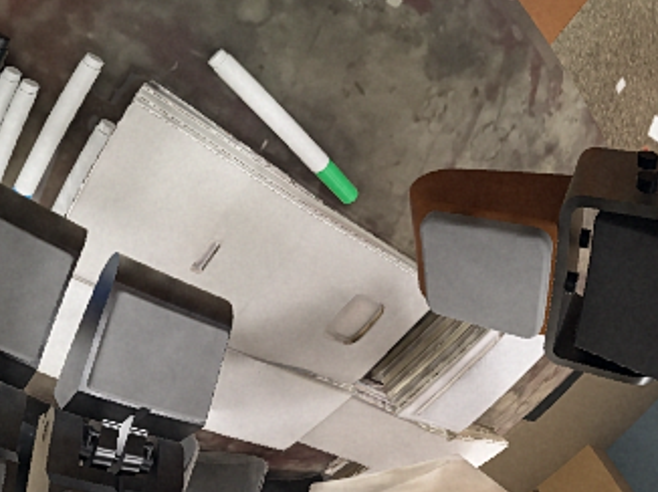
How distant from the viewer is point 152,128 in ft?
0.653

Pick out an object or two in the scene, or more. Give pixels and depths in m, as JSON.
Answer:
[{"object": "white marker", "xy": [239, 83], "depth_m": 0.225}]

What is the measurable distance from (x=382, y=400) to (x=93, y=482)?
351 millimetres

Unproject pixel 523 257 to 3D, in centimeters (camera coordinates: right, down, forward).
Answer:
(3.2, 0.2, 6.8)

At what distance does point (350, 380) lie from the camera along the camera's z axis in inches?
14.34

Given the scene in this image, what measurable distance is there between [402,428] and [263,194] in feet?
0.946

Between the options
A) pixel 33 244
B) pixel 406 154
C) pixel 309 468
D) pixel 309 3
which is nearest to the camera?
pixel 33 244

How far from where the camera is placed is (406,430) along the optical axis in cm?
41.2

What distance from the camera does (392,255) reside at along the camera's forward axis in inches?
12.08

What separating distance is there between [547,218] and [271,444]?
0.372m

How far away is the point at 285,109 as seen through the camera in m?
0.253

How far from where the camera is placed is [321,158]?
10.36 inches

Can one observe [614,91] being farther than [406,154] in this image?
Yes

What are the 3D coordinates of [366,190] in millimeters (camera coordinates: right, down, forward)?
(25, -37, 299)

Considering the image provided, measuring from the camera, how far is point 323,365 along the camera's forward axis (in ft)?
1.111

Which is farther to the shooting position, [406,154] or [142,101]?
[406,154]

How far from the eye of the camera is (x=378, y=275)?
0.307 metres

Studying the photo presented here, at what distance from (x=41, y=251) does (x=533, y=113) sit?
335 millimetres
